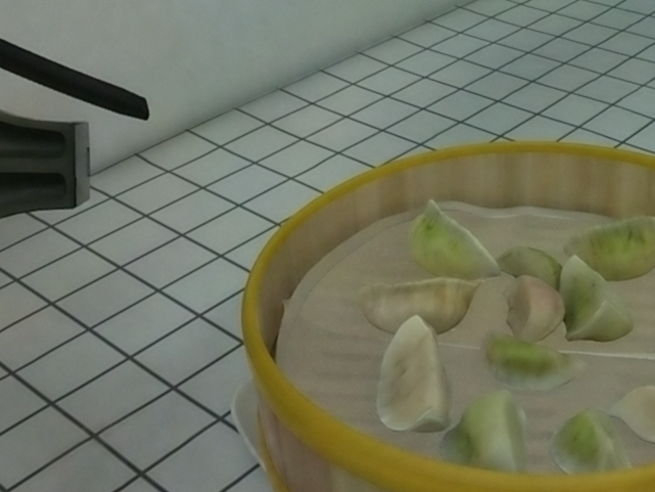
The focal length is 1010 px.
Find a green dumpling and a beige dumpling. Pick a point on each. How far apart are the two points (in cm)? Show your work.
Green dumpling: at (604, 319), depth ≈ 45.3 cm
Beige dumpling: at (420, 378), depth ≈ 42.3 cm
Difference across the image ≈ 8.4 cm
Depth difference = 45.3 - 42.3 = 3.0 cm
Straight-line distance = √(difference across the image² + depth difference²) = √(8.4² + 3.0²) = 8.9 cm
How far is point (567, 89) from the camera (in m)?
0.836
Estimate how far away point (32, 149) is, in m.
0.231
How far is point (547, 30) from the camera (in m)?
0.950
